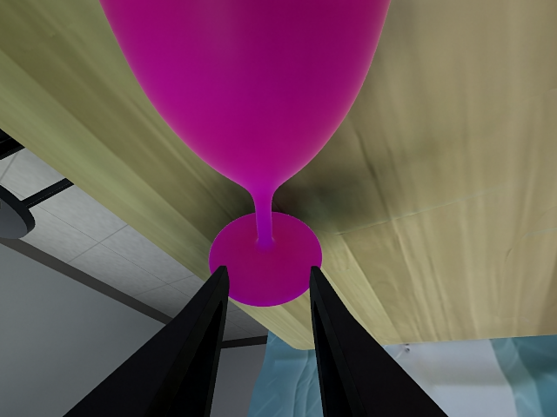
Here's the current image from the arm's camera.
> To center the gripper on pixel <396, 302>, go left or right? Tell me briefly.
right
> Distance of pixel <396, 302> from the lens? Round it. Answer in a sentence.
It's 25 centimetres away.
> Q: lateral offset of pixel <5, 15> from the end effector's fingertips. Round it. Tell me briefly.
Probably 13 centimetres left.
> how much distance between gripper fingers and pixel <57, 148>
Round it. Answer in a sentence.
It measures 18 centimetres.
